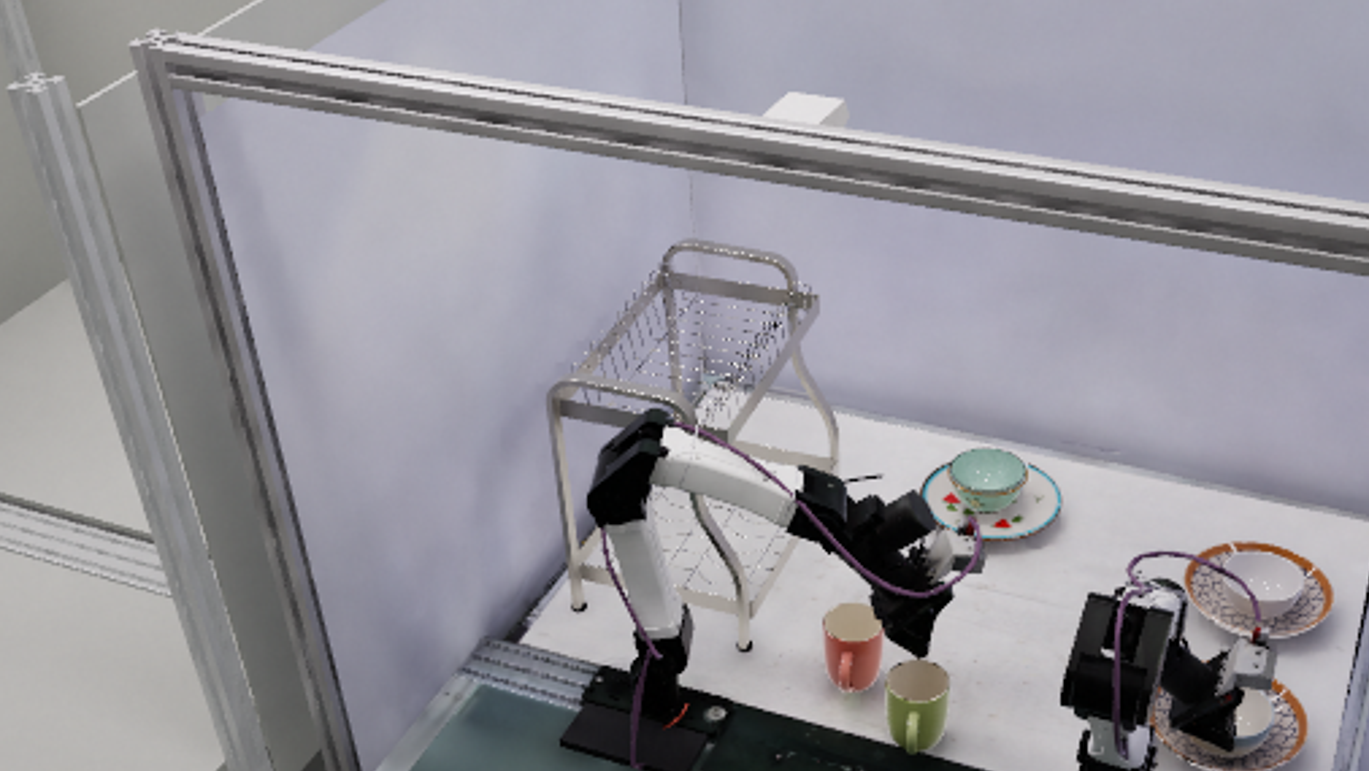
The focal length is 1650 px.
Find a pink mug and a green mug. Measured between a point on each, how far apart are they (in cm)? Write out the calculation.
Pink mug: pixel (859, 647), depth ≈ 218.4 cm
Green mug: pixel (915, 712), depth ≈ 209.8 cm
Gap in the image plane ≈ 10.0 cm
Depth gap = 218.4 − 209.8 = 8.6 cm
Total distance = √(gap in the image plane² + depth gap²) = √(10.0² + 8.6²) = 13.2 cm
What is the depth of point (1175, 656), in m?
1.994
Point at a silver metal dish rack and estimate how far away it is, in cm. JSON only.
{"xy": [769, 296], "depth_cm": 241.0}
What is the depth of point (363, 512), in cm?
201.6
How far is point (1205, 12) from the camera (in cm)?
220.3
